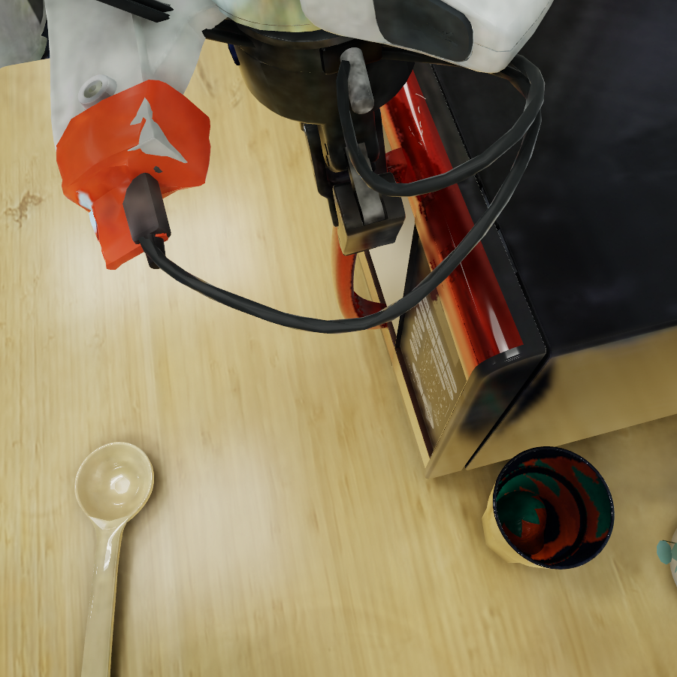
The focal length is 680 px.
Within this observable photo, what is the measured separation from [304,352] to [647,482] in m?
0.315

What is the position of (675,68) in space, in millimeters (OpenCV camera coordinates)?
(187, -150, 374)

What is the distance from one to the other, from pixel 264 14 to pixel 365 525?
440mm

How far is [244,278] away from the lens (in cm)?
66.1

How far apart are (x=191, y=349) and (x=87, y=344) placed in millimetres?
100

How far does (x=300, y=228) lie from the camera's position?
26.74 inches

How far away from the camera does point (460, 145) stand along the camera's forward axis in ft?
1.164

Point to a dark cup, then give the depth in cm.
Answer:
(571, 481), 48.5 cm

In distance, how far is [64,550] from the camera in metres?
0.574

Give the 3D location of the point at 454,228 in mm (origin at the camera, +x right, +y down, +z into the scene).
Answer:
(58, -55, 340)

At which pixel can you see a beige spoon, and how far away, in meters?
(107, 482), 0.590 meters

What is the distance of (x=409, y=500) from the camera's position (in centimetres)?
57.5

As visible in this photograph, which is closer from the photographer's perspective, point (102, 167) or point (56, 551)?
point (102, 167)

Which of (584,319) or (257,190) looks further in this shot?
(257,190)

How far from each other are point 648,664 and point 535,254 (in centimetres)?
37.3

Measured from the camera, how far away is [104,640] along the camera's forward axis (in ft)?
1.729

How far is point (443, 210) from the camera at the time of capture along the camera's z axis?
0.346 meters

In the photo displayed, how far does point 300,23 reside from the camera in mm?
219

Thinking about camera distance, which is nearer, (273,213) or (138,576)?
(138,576)
